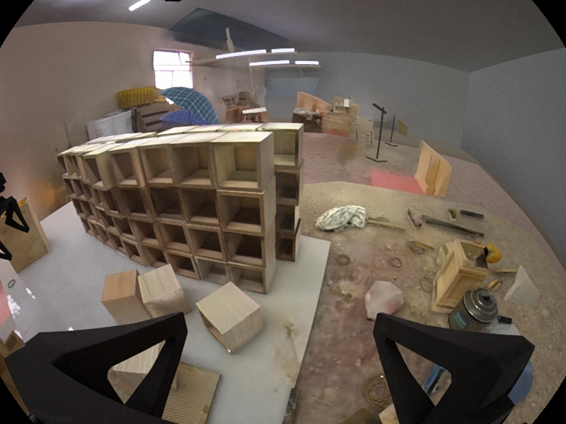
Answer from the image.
Query: Tell me by how much the rag at x=340, y=220 is farther from the camera than the grid box at x=206, y=207. No need to be exact.
Result: Estimated 0.27 m.
Query: Tell me by how much the wooden box at x=471, y=260 is farther from the camera than the metallic canister at x=474, y=319. No need to be exact.
Result: Estimated 0.11 m.
Query: Tell me by how much the spot at x=197, y=374 is farther from the camera than the spot at x=395, y=394. No need to be exact.
Result: Estimated 0.25 m.
Query: Tell me by how much the spot at x=107, y=244 is farther from the camera than the spot at x=197, y=238. No need to be exact.
Result: Estimated 0.13 m.
Query: Tell me by how much the spot at x=36, y=232 is farther from the camera than the spot at x=99, y=367. No need to be exact.
Result: Estimated 0.46 m.
Query: How far does the spot at x=130, y=234 lie from the point of view of this shot? No need to be exact.
Result: Around 0.54 m.
Query: How far does the rag at x=340, y=220 sit from the metallic canister at x=474, y=319? No need to be exact.
Result: 0.53 m or so.
Query: The wooden box at x=471, y=260 from the grid box at x=206, y=207, distance? No need to be exact.
Result: approx 0.67 m
